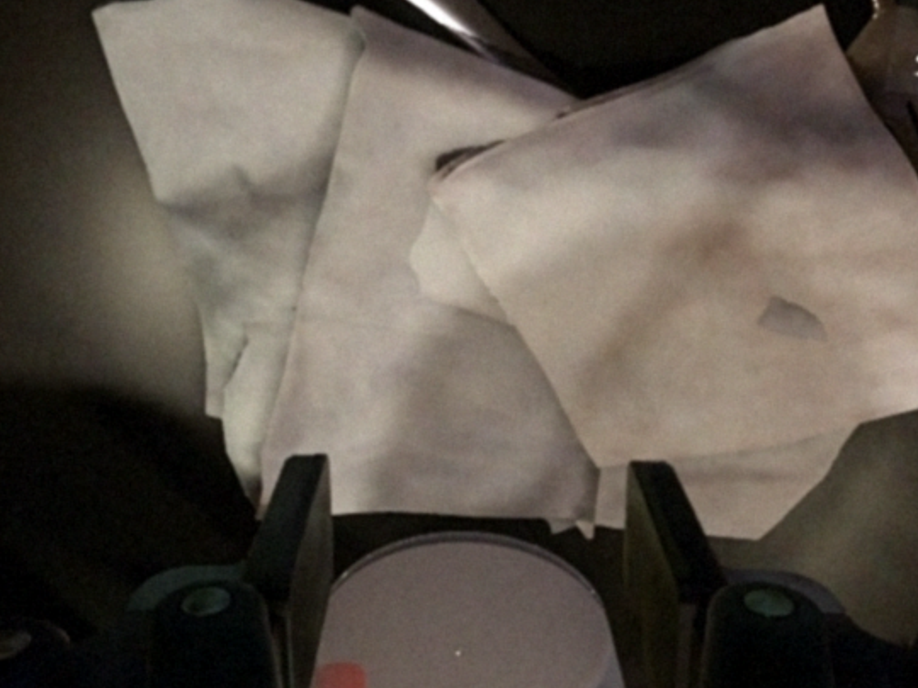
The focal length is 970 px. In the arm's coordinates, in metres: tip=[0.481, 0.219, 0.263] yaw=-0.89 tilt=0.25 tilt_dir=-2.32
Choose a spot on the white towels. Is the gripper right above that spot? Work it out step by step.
White towels: at (335, 107)
Going straight down, the gripper lands at: (443, 69)
Gap right in the image ≈ -0.040 m
Gap up in the image ≈ -0.015 m
Image right, in the arm's axes = (cos(yaw), sin(yaw)) = (cos(-0.89), sin(-0.89)) = (0.629, -0.777)
Image up, in the arm's axes = (-sin(yaw), cos(yaw)) = (0.777, 0.629)
Move = gap right × image right + gap up × image up = -0.040 × (0.629, -0.777) + (-0.015) × (0.777, 0.629) = (-0.037, 0.022) m
New position = tip + move = (0.481, 0.219) + (-0.037, 0.022) = (0.444, 0.241) m
Length of the move = √((-0.037)² + 0.022²) = 0.043 m
Lined up (within 0.02 m)? 0.043 ≥ 0.02, so no
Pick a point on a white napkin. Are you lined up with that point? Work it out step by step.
White napkin: at (753, 199)
Going straight down, the gripper lands at: (443, 69)
Gap right in the image ≈ 0.113 m
Gap up in the image ≈ -0.042 m
Image right, in the arm's axes = (cos(yaw), sin(yaw)) = (cos(-0.89), sin(-0.89)) = (0.629, -0.777)
Image up, in the arm's axes = (-sin(yaw), cos(yaw)) = (0.777, 0.629)
Move = gap right × image right + gap up × image up = 0.113 × (0.629, -0.777) + (-0.042) × (0.777, 0.629) = (0.038, -0.114) m
New position = tip + move = (0.481, 0.219) + (0.038, -0.114) = (0.519, 0.105) m
Length of the move = √(0.038² + (-0.114)²) = 0.120 m
Lined up (within 0.02 m)? 0.120 ≥ 0.02, so no
